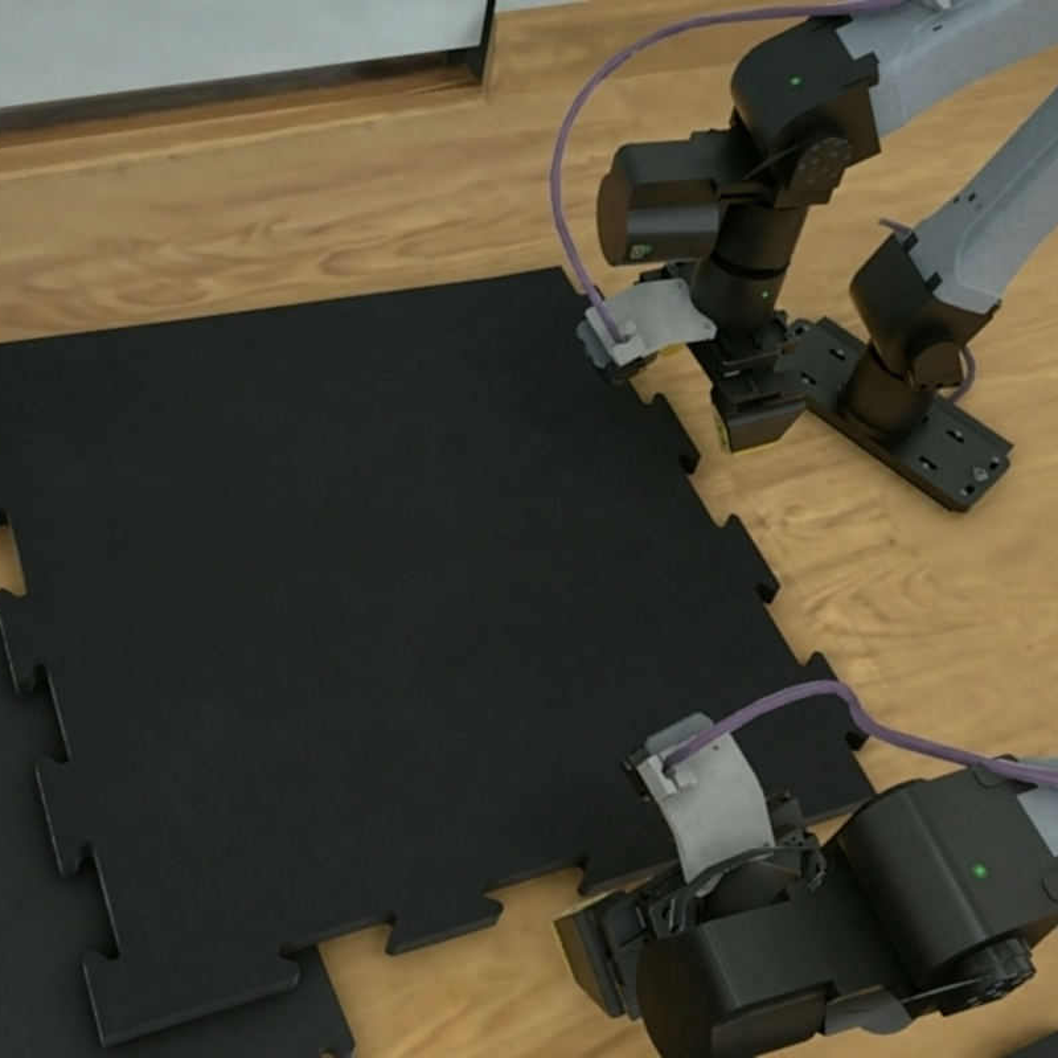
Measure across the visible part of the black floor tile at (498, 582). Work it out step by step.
Physical size ≈ 47.4 cm
Opposite edges: (51, 691), (743, 523)
Apparent size = √((743 - 51)² + (691 - 523)²) = 712 px
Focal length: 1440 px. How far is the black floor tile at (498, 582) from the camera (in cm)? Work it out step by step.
Depth = focal length · physical size / apparent size = 1440 · 47.4 / 712 = 95.9 cm
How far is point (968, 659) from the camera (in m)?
0.980
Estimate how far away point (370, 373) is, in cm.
103.5
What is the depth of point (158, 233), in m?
1.129
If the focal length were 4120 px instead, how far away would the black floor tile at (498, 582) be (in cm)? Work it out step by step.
Depth = focal length · physical size / apparent size = 4120 · 47.4 / 712 = 274.3 cm
